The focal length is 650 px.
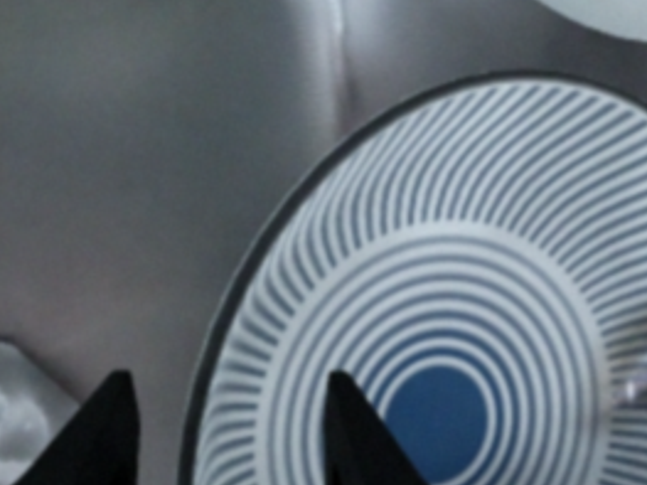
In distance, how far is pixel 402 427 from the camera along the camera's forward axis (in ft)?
0.557

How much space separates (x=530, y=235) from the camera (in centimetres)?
17.2

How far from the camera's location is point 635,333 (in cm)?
17.5

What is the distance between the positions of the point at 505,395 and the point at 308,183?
11.1 centimetres

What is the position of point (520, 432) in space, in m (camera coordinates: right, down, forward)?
(0.059, 0.054, 0.179)

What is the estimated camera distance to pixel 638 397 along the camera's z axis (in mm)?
176

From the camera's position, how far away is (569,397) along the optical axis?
0.181 metres

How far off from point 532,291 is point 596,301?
0.067 feet

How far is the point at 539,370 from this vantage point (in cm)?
18.1

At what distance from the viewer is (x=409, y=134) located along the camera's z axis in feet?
0.394

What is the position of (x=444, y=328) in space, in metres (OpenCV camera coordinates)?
(0.033, 0.023, 0.173)

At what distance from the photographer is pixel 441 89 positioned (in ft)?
0.356

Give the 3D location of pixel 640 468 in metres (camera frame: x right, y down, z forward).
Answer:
(0.098, 0.064, 0.172)

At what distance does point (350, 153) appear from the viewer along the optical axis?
102mm

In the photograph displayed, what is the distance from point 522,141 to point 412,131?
3.8 cm
